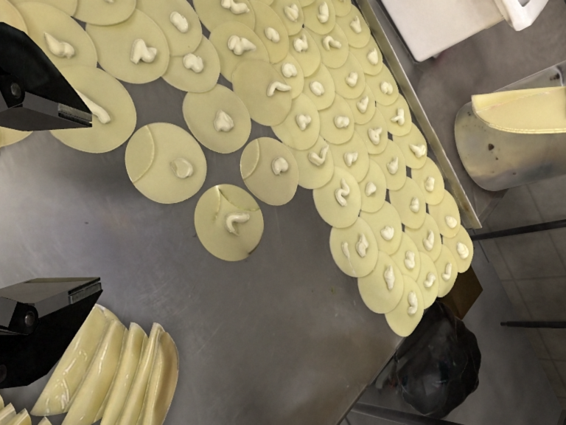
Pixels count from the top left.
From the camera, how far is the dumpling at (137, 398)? approximately 34.4 cm
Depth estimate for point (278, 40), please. approximately 56.0 cm
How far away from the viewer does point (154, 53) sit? approximately 44.0 cm
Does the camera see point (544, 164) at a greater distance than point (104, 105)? yes
